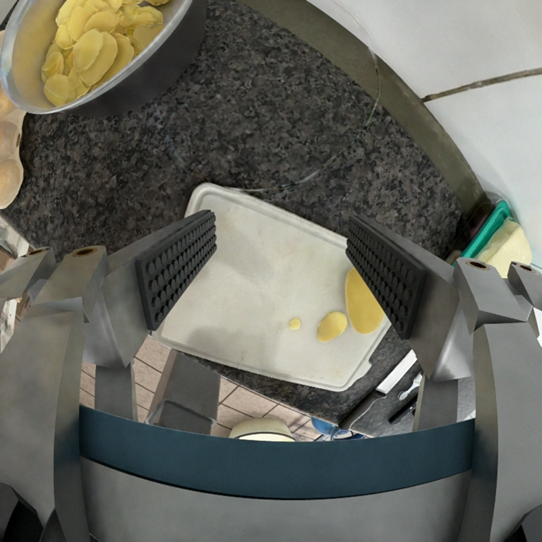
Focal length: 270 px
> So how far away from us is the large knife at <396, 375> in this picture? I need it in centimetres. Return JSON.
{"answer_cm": 46.8}
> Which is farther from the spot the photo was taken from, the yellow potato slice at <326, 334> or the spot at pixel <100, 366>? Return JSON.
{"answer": "yellow potato slice at <326, 334>"}
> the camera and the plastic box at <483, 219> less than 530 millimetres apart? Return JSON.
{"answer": true}
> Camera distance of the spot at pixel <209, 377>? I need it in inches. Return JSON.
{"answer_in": 25.5}
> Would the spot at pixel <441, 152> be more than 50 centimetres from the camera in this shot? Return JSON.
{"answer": false}
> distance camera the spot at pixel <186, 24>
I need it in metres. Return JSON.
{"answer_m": 0.170}
